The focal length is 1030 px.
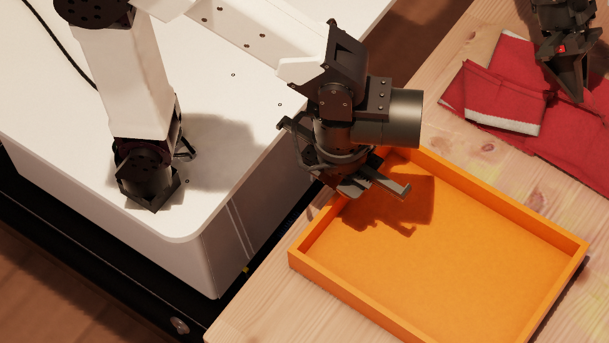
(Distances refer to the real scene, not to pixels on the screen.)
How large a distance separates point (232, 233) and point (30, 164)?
427 millimetres

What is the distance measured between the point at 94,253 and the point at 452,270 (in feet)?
3.029

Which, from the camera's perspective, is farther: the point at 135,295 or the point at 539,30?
the point at 135,295

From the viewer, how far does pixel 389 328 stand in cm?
116.1

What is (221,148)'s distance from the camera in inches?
50.96

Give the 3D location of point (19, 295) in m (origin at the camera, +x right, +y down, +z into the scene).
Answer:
(-0.569, 0.247, 2.046)

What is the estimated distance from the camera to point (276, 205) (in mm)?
1853

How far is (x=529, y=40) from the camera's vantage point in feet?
4.538

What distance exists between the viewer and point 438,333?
116.3 centimetres

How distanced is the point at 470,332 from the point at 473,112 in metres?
0.289

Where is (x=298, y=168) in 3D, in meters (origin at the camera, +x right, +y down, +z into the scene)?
(-0.011, -0.005, 1.858)

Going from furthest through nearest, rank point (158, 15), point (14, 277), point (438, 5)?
1. point (438, 5)
2. point (14, 277)
3. point (158, 15)

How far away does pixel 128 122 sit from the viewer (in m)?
1.090

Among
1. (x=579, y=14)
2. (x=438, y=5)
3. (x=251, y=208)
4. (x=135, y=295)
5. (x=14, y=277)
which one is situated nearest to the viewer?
(x=579, y=14)

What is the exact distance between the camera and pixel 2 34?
1.411 m

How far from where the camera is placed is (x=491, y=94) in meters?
1.269

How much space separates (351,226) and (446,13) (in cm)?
124.3

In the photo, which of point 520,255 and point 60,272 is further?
point 60,272

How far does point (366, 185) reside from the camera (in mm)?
1140

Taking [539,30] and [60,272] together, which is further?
[60,272]

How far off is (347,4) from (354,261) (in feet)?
1.268

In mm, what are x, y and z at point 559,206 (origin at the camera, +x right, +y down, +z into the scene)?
(309, 43, 1247)

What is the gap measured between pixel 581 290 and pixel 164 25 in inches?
25.50
